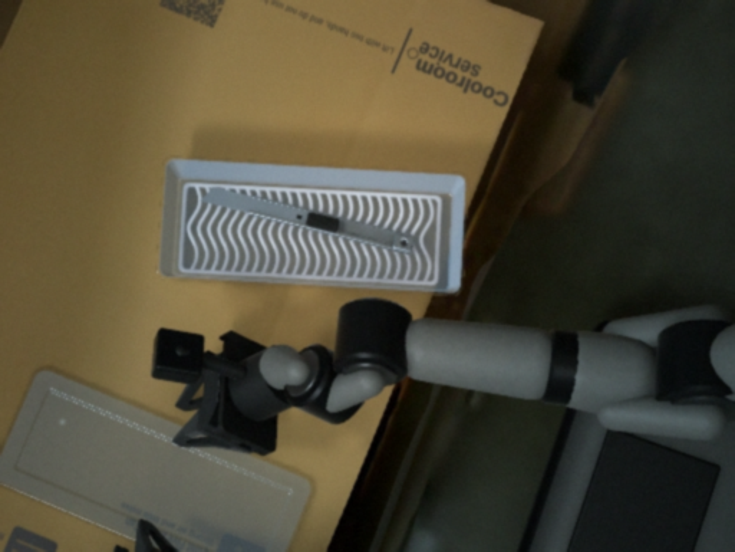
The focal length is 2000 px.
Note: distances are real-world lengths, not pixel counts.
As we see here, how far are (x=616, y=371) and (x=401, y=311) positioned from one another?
188 mm

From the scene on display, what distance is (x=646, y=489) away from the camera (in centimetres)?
249.4

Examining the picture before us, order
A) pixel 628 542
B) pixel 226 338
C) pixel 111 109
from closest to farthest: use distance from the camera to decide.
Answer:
1. pixel 226 338
2. pixel 111 109
3. pixel 628 542

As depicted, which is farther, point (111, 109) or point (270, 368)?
point (111, 109)

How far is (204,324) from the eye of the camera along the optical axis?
1901 millimetres

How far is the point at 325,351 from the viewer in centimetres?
170.4

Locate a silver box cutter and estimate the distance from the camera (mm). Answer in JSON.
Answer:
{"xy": [391, 240], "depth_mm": 1902}

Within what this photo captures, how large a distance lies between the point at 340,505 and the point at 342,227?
262 mm

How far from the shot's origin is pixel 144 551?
5.791 ft

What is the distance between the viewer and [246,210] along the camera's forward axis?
190.1 centimetres

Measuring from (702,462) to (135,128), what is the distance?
3.095ft

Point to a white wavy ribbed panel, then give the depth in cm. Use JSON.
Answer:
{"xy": [438, 226], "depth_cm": 190.5}

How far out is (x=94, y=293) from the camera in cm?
190.1

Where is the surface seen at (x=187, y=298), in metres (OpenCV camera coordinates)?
(-0.172, 0.021, 1.903)

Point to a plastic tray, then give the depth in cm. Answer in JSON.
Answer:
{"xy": [415, 181], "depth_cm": 188.4}

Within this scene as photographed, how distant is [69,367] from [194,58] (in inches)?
12.58

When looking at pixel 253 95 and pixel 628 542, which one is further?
pixel 628 542

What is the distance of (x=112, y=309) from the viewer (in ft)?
6.234

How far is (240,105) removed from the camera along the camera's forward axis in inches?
75.72

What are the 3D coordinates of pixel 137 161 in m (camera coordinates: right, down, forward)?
(-0.221, -0.109, 1.916)
